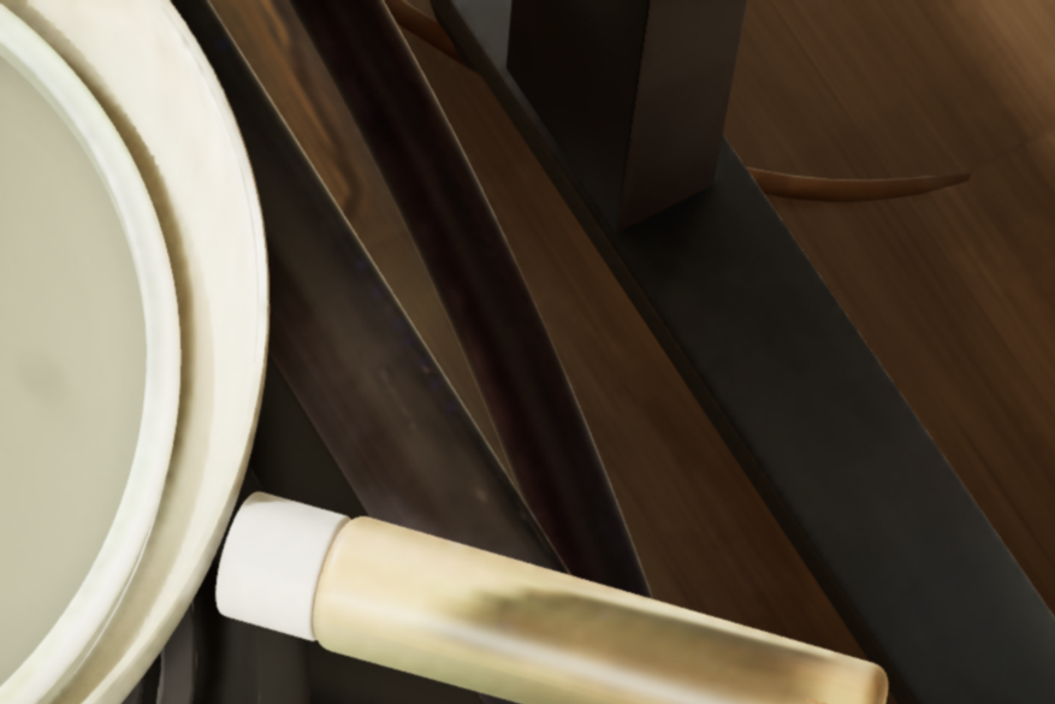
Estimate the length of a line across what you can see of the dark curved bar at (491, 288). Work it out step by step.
Real size ~ 2.3 cm
Opposite edges: (445, 311), (523, 274)
Size in the image = sqrt((523 - 445)**2 + (311 - 274)**2) = 86 px
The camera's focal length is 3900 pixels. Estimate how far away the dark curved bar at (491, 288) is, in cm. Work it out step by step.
Depth = focal length * real size / size in the image = 3900 * 2.3 / 86 = 104.3 cm
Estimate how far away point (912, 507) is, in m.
1.81
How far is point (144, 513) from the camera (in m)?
0.88
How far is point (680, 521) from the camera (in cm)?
191.4
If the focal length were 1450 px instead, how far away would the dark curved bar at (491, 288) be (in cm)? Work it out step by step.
Depth = focal length * real size / size in the image = 1450 * 2.3 / 86 = 38.8 cm
